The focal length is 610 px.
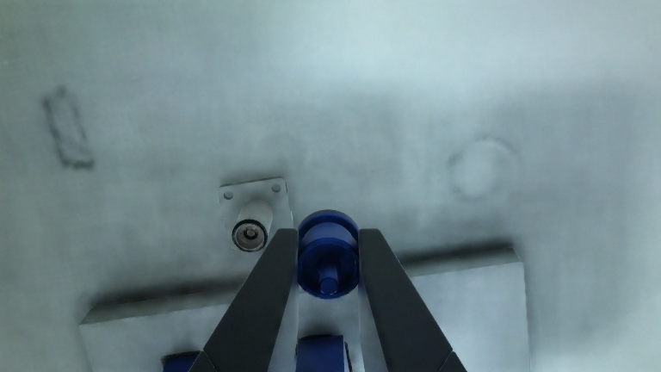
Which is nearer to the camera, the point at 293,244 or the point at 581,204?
the point at 293,244

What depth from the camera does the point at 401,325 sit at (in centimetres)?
9.7

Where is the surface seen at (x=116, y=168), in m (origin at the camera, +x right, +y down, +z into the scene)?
(-0.054, -0.004, 0.155)

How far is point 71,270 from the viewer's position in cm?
16.4

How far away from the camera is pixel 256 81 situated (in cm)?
14.8

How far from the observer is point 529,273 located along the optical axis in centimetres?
16.4

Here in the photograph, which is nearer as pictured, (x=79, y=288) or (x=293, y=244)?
(x=293, y=244)

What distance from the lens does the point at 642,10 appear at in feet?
0.471

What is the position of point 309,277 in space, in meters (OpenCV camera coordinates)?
(-0.004, 0.018, 0.121)

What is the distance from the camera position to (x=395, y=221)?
6.28 inches

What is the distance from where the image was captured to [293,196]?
157 millimetres

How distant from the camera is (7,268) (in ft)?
0.536

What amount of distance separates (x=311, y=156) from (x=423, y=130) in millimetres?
29

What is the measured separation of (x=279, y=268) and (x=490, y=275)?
0.222 ft

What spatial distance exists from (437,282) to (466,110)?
0.044m

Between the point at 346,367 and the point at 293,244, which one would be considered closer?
the point at 293,244

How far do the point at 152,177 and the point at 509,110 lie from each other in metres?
0.091

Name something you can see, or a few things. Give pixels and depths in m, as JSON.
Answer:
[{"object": "blue stepped cylinder", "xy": [328, 264], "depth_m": 0.117}]
